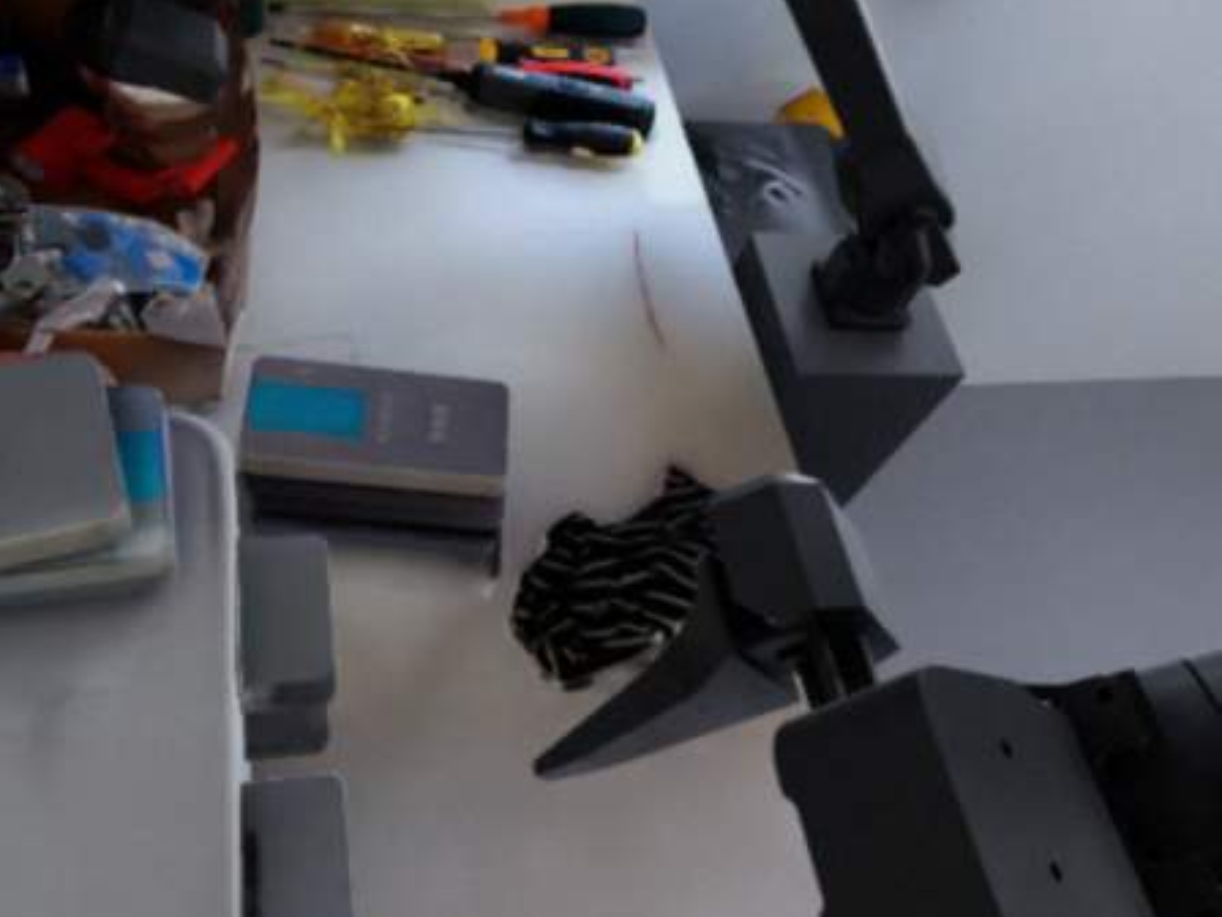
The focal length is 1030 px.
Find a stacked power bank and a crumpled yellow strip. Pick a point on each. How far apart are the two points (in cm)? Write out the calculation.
Stacked power bank: pixel (383, 539), depth ≈ 59.8 cm
Crumpled yellow strip: pixel (405, 99), depth ≈ 78.7 cm
Difference across the image ≈ 31.6 cm
Depth difference = 78.7 - 59.8 = 18.9 cm
Distance = sqrt(difference across the image^2 + depth difference^2) = sqrt(31.6^2 + 18.9^2) = 36.8 cm
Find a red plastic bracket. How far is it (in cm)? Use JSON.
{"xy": [53, 154], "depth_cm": 69.3}
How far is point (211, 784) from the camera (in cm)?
31.3
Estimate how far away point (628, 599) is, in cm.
60.3
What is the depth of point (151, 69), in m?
0.54
